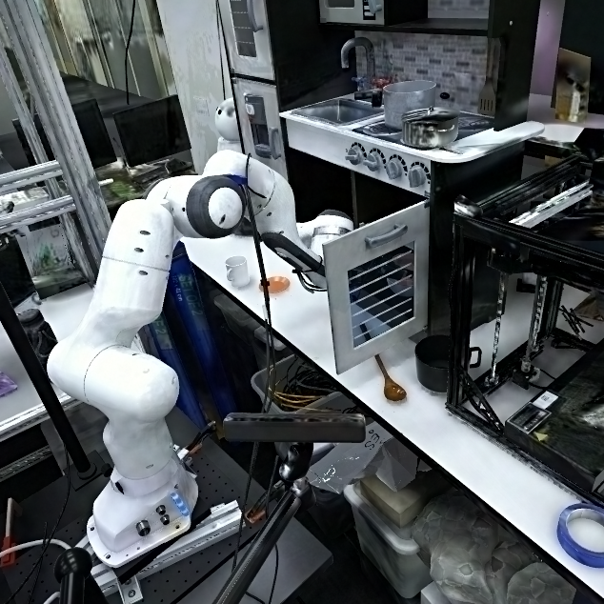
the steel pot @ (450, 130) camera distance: 42.0in
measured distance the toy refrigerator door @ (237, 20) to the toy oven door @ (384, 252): 34.5in
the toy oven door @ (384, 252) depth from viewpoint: 43.7in
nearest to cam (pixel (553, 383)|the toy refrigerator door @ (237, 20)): Pixel (553, 383)
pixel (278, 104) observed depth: 58.5in
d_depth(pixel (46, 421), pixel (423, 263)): 33.0in
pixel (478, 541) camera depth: 47.0in
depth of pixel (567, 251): 30.3in
